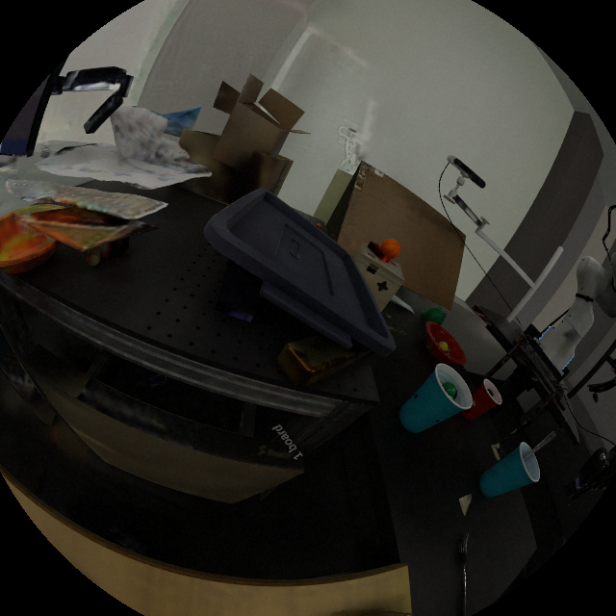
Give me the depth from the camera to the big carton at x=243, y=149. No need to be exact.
I'd estimate 49 cm.

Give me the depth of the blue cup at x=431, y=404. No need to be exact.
I'd estimate 33 cm.

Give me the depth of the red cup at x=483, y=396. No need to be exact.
I'd estimate 43 cm.

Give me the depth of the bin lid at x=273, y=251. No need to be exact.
I'd estimate 29 cm.

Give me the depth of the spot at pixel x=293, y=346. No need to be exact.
I'd estimate 25 cm.

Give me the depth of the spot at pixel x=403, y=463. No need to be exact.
I'd estimate 31 cm.

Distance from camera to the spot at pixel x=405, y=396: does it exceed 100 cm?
nope

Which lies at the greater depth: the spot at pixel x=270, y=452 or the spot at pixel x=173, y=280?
The spot at pixel x=270, y=452, I'd say.

